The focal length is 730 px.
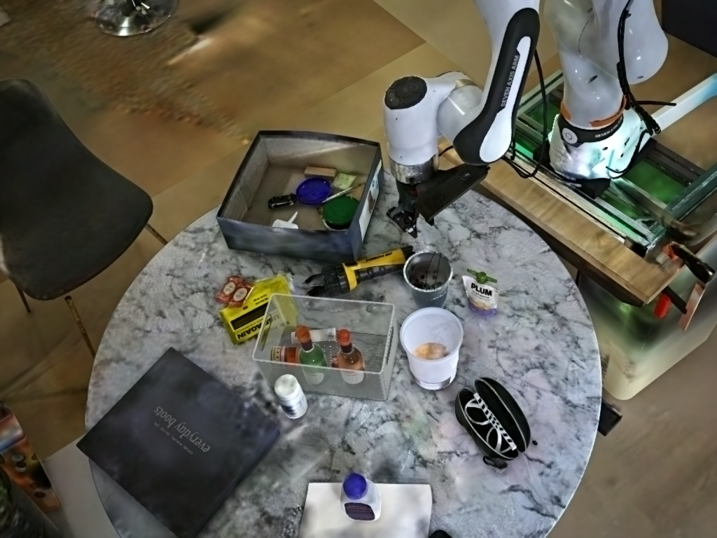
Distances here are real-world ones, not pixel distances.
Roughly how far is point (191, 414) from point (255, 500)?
21.4cm

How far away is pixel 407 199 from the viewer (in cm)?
133.6

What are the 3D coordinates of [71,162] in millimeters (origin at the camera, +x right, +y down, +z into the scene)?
(-895, -331, 2280)

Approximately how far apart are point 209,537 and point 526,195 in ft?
3.132

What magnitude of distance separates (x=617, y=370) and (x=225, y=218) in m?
1.159

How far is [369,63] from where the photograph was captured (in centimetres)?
310.7

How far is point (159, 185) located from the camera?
2.854 m

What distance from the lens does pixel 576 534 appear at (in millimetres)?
1933

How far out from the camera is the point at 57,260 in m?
2.085

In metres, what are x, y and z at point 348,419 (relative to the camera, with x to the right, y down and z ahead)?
(-0.020, 0.293, 1.418)

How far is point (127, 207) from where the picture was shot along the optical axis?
2.165m

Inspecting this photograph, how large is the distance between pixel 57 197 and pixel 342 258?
43.89 inches

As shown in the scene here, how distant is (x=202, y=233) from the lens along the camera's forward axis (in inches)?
68.42

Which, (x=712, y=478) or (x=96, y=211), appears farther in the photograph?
(x=96, y=211)

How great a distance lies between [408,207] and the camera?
1.359 m

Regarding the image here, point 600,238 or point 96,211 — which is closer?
point 600,238

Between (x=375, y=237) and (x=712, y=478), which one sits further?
(x=712, y=478)
